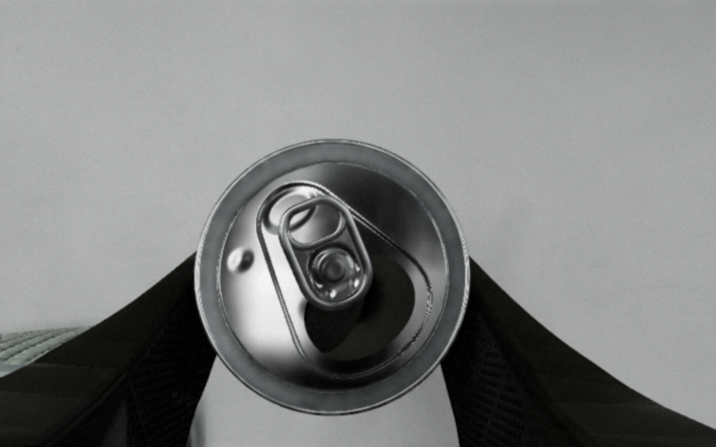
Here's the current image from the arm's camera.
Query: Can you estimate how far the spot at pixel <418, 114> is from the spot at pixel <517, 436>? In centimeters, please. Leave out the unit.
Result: 30.1
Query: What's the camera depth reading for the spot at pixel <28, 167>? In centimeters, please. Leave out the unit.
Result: 32.4
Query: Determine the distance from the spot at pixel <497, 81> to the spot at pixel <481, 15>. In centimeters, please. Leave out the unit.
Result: 5.7
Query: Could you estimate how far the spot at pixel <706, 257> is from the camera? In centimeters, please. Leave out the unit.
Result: 33.6
